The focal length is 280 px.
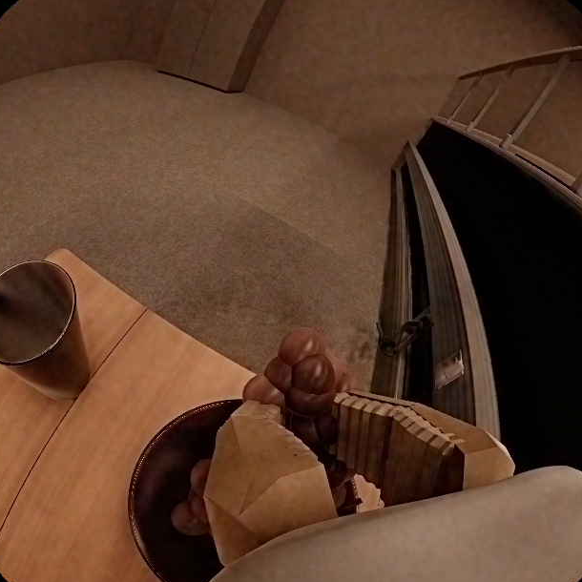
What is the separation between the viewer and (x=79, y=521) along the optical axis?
0.11 meters

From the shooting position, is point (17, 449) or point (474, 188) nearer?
point (17, 449)

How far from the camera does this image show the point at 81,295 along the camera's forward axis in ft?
0.75

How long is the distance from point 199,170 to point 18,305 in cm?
135.3

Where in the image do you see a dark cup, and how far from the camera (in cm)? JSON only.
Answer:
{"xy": [40, 339], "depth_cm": 16.4}

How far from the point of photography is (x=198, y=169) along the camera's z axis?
129.8cm

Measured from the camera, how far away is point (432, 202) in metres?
1.13

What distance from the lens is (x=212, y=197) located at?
1.19m

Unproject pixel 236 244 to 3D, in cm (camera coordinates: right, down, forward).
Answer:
(-21.1, -17.8, 104.7)

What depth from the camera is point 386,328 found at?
108.9cm

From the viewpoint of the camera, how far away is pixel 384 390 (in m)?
0.88

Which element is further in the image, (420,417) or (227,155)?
(227,155)

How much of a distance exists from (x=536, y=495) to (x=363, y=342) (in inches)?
40.02

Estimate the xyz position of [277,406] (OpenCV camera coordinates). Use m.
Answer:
(-0.006, 0.051, 0.115)

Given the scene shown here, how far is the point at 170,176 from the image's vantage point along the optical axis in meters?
1.17

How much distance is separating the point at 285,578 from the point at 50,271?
0.20 meters

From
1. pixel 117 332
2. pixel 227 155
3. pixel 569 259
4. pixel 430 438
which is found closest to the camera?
pixel 430 438

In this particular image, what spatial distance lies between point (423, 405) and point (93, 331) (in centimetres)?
26.5
